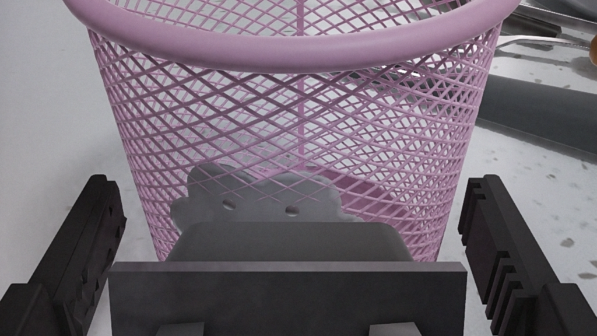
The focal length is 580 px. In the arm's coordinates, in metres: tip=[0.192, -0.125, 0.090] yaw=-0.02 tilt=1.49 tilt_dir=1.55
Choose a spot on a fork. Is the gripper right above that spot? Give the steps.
Fork: at (586, 46)
Where the gripper would land: (296, 287)
Gap right in the picture ≈ 0.121 m
Gap up in the picture ≈ 0.115 m
Picture right, in the arm's axes = (cos(yaw), sin(yaw)) = (cos(-0.02), sin(-0.02)) = (1.000, -0.020)
Picture up, in the arm's axes = (-sin(yaw), cos(yaw)) = (0.020, 1.000)
Move = gap right · picture right + gap up · picture up = 0.121 · (1.000, -0.020) + 0.115 · (0.020, 1.000) = (0.123, 0.113) m
New position = tip + move = (0.192, -0.125) + (0.123, 0.113) = (0.315, -0.012) m
Length of the move = √(0.123² + 0.113²) = 0.167 m
Lined up (within 0.02 m)? 0.167 ≥ 0.02, so no
